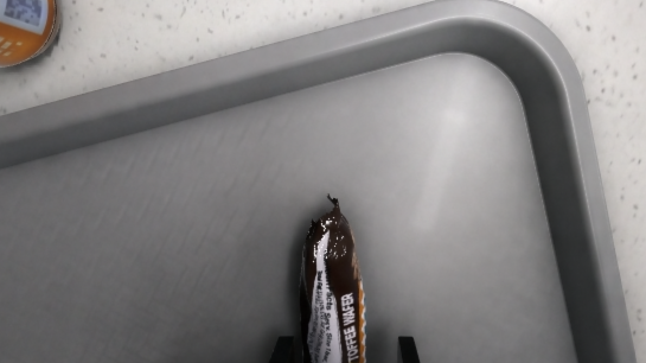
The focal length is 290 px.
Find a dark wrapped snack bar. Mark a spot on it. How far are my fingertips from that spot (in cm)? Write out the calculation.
Where the fingertips would meet: at (346, 350), depth ≈ 14.0 cm
Dark wrapped snack bar: at (343, 332), depth ≈ 13.3 cm
Forward = object depth - fingertip depth = 13.3 - 14.0 = -0.7 cm
Right of the fingertips ≈ -0.1 cm
Down from the fingertips ≈ -1.3 cm
Total distance = √(forward² + right² + down²) = √((-0.7)² + (-0.1)² + (-1.3)²) = 1.5 cm
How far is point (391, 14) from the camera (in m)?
0.129
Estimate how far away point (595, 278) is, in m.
0.141
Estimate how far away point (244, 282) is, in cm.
15.4
